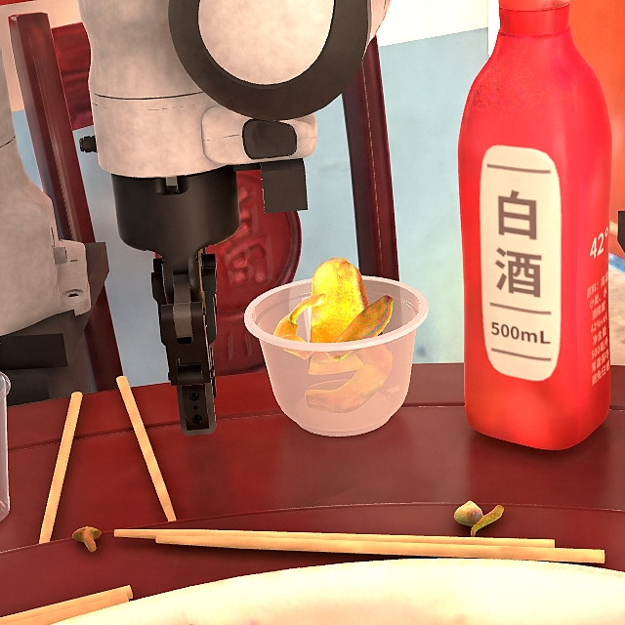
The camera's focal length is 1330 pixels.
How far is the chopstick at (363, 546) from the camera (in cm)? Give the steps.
Real size ≈ 22.4 cm
Opposite edges: (156, 538), (604, 556)
Apparent size = √((604 − 156)² + (556 − 538)²) = 448 px
Depth = focal length × real size / apparent size = 1330 × 22.4 / 448 = 66.5 cm
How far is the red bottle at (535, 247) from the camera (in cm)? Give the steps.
Real size ≈ 26.2 cm
Opposite edges: (535, 10), (535, 448)
Apparent size = 448 − 10 = 438 px
Depth = focal length × real size / apparent size = 1330 × 26.2 / 438 = 79.6 cm
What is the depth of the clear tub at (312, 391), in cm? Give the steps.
Real size ≈ 9.5 cm
Opposite edges: (264, 361), (412, 352)
Apparent size = √((412 − 264)² + (361 − 352)²) = 148 px
Depth = focal length × real size / apparent size = 1330 × 9.5 / 148 = 85.4 cm
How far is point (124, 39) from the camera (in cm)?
73.5
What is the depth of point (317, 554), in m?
0.67
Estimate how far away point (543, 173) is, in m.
0.74
